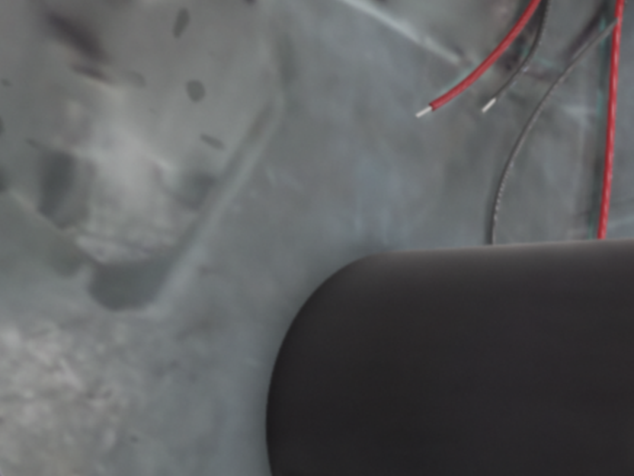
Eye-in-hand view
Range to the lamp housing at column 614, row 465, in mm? It's 286 millimetres away.
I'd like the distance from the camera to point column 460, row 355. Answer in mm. Around 333 millimetres.
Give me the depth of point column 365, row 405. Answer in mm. Close to 357 millimetres.
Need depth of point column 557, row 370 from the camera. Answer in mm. 305 millimetres from the camera.
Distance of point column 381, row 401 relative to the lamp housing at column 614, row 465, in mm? 81 millimetres or so.
